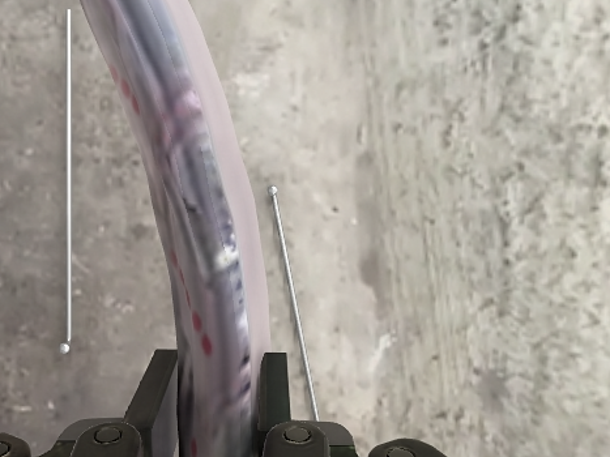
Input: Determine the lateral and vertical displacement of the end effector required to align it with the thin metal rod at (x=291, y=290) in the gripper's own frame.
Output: In the tool frame, pointing the fingers straight at the thin metal rod at (x=291, y=290) calls for a shift of 2.2 centimetres to the right and 1.9 centimetres down.
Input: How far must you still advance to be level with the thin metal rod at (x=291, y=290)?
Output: 13.1 centimetres along the approach axis.
